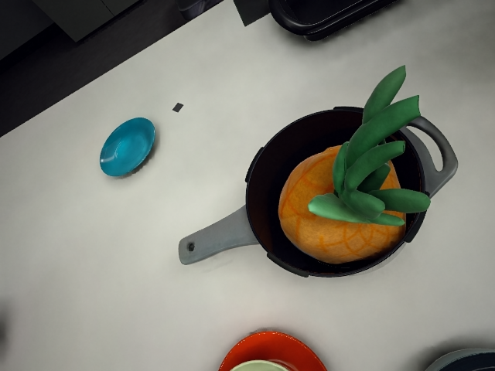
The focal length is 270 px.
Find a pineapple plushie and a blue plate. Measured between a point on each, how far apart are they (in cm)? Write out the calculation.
Pineapple plushie: at (327, 205), depth ≈ 12.8 cm
Blue plate: at (141, 134), depth ≈ 40.9 cm
Gap across the image ≈ 21.3 cm
Depth gap = 40.9 − 12.8 = 28.1 cm
Total distance = √(gap across the image² + depth gap²) = √(21.3² + 28.1²) = 35.3 cm
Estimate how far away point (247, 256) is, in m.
0.271
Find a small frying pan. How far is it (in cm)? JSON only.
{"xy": [445, 360], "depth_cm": 17.3}
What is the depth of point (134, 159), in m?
0.391
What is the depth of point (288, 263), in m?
0.181
